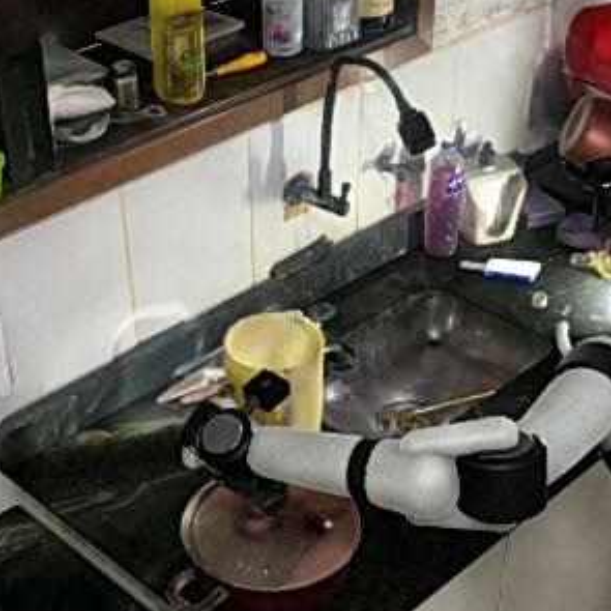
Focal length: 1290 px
**Of the spot at pixel (x=576, y=603) and the spot at pixel (x=508, y=444), which lies nearer to the camera?**
the spot at pixel (x=508, y=444)

**How far from the camera would you say the spot at pixel (x=276, y=448) is?**
129 cm

**For this image, is the camera closer to the spot at pixel (x=469, y=500) or not, when compared with the spot at pixel (x=143, y=160)?**
yep

